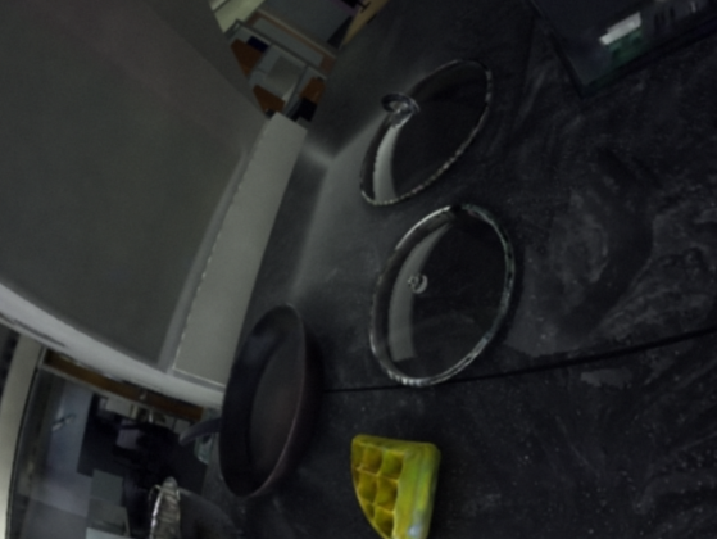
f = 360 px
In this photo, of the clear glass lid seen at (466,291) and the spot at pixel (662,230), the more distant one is the clear glass lid seen at (466,291).
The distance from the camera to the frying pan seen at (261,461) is 44.4 cm.
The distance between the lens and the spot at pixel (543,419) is 18.8 cm.
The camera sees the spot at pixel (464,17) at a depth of 51.1 cm.
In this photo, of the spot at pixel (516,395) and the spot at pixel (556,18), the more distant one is the spot at pixel (556,18).
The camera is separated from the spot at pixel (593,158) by 22.7 cm.
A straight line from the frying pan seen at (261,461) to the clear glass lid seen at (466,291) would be 37.9 cm long.
